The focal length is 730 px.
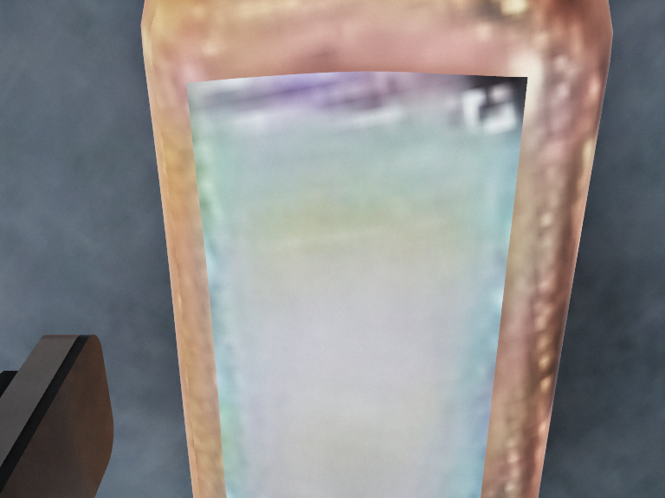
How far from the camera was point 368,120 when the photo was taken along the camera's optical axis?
0.289ft

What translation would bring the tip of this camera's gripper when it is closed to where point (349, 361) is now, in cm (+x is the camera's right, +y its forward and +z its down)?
(-0.6, -1.1, -0.2)

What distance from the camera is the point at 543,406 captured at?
0.366ft

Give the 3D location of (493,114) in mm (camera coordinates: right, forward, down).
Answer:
(19, 88, -16)

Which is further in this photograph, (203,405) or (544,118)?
(203,405)

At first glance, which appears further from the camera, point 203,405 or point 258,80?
point 203,405

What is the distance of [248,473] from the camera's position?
11.3 cm

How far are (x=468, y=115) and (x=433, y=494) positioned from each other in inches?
2.37

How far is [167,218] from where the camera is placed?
0.102 metres

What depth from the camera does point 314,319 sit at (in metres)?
0.101

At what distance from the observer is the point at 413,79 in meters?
0.086

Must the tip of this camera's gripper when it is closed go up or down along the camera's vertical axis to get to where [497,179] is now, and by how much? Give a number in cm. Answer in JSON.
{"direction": "up", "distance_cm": 2.7}

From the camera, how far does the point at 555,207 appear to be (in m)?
0.096

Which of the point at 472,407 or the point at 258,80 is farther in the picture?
the point at 472,407

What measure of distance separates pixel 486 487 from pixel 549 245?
4.2cm

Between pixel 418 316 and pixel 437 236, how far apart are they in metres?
0.012

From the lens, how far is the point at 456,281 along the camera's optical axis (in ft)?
0.321

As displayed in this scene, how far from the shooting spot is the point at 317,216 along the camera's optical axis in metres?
0.094

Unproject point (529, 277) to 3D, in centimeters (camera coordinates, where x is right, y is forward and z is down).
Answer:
(2.7, 10.0, 0.4)

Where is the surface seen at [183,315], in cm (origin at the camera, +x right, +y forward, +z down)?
(-2.2, 10.7, 1.0)

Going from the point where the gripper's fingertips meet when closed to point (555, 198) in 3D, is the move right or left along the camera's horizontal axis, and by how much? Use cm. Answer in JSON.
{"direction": "right", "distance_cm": 2.0}

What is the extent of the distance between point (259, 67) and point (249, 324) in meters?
0.035

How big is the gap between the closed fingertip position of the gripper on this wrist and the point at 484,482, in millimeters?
24

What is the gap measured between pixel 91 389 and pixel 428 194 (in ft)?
0.177
